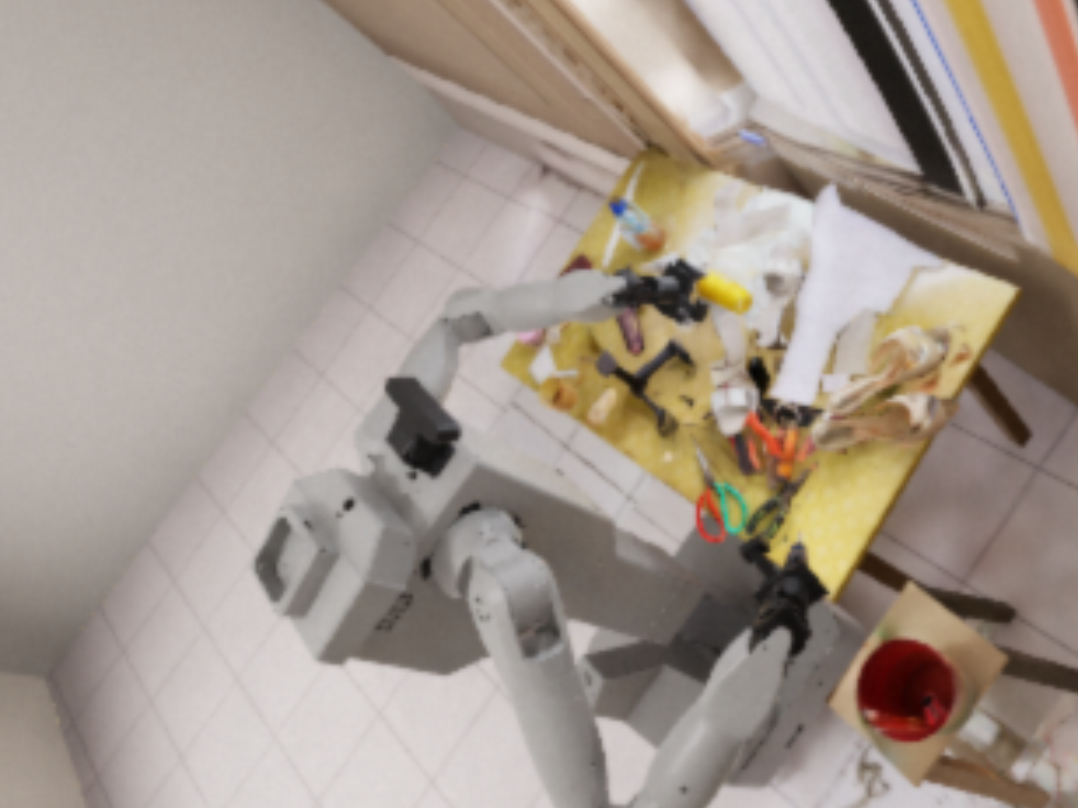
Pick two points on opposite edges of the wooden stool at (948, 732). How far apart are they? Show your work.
Real size ≈ 31.5 cm
Opposite edges: (913, 783), (1009, 647)
Size in the image = sqrt((1009 - 913)^2 + (783 - 647)^2) = 166 px
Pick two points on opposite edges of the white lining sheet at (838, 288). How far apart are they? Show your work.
Real size ≈ 42.0 cm
Opposite edges: (770, 390), (881, 226)
Size in the image = sqrt((881 - 770)^2 + (390 - 226)^2) = 198 px
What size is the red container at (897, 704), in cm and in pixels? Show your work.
Real size ≈ 21.3 cm
Opposite edges: (854, 689), (973, 689)
Size in the image = 973 - 854 = 119 px
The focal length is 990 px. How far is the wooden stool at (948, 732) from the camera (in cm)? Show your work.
Depth = focal length * real size / size in the image = 990 * 31.5 / 166 = 187.9 cm
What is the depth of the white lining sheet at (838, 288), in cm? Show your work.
Depth = focal length * real size / size in the image = 990 * 42.0 / 198 = 210.0 cm
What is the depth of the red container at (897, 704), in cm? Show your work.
Depth = focal length * real size / size in the image = 990 * 21.3 / 119 = 177.2 cm
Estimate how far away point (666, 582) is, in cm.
209.7
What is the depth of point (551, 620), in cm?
161.3
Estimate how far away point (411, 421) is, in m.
1.571
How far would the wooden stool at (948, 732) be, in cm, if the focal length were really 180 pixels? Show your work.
Depth = focal length * real size / size in the image = 180 * 31.5 / 166 = 34.2 cm
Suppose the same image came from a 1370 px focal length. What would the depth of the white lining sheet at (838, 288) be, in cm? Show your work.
Depth = focal length * real size / size in the image = 1370 * 42.0 / 198 = 290.6 cm
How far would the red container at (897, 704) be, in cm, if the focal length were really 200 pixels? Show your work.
Depth = focal length * real size / size in the image = 200 * 21.3 / 119 = 35.8 cm
